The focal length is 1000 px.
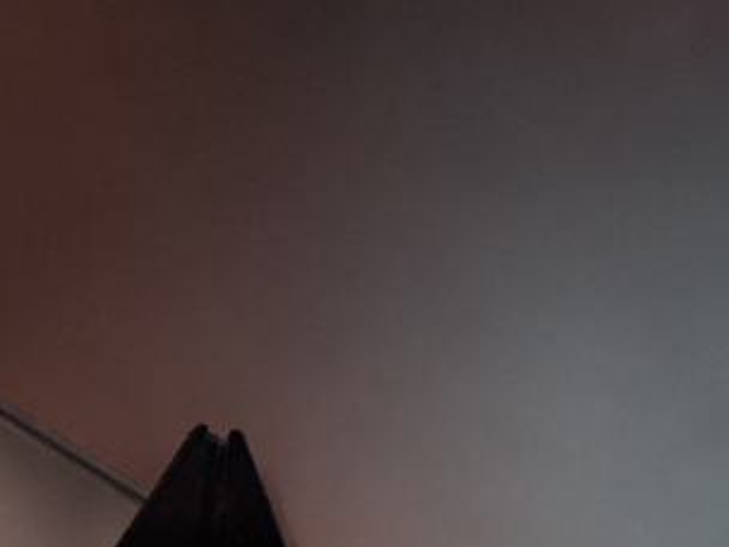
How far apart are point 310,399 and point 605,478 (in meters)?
0.041

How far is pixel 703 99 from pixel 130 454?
0.111 metres

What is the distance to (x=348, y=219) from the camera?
0.152 m

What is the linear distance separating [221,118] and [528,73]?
0.174 feet

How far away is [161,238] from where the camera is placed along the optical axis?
5.80 inches

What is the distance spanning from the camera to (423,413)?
138mm

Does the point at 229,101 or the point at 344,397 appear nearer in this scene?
the point at 344,397

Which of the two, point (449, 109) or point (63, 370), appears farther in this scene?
point (449, 109)

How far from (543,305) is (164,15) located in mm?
81

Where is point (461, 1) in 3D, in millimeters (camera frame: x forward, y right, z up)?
(177, 17, 49)

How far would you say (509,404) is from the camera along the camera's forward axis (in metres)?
0.140

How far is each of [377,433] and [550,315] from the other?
1.26 inches

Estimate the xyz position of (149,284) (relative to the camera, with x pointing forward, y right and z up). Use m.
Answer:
(0.143, -0.031, -0.002)

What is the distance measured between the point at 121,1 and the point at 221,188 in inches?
1.69

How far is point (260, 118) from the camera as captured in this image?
0.160 m

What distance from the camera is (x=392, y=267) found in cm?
14.9

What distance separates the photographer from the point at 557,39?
0.175 meters

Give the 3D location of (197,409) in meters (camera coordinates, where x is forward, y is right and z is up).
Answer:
(0.135, -0.023, -0.018)

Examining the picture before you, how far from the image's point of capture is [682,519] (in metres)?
0.134

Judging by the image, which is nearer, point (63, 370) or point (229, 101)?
point (63, 370)

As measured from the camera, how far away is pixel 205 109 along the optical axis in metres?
0.160
